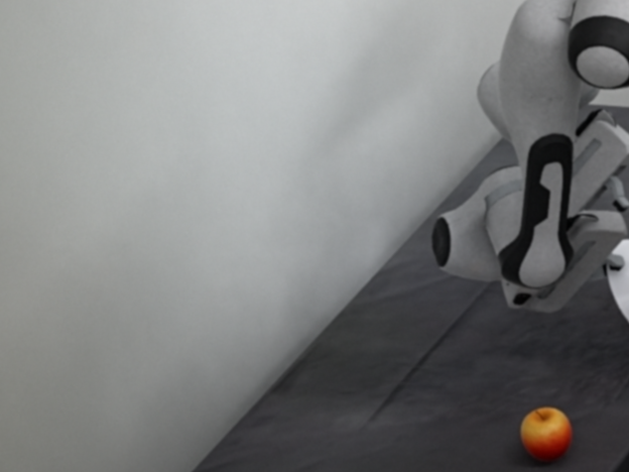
Please report the distance between the lens and point column 6, row 201. Use meters. Format: JSON Answer: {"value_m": 3.73}
Quick one: depth of point column 568, row 327, in meters? Format: JSON Answer: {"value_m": 4.12}
How far apart are point column 568, row 327 and point column 6, row 201 in real space, point to point, in meters? Format: JSON Answer: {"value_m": 0.89}
what depth is point column 446, row 255 at
Use meters. Format: JSON Answer: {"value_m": 3.81}
Distance between point column 389, row 116 and point column 446, row 255 please
Use meters. Format: JSON Answer: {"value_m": 0.73}
Estimate the camera's range to point column 389, row 116. Use meters. Format: JSON Answer: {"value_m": 4.50}
Find the real distance, not the image one, between point column 339, row 90 and point column 161, row 401. Use meters. Format: JSON Answer: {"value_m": 0.62}
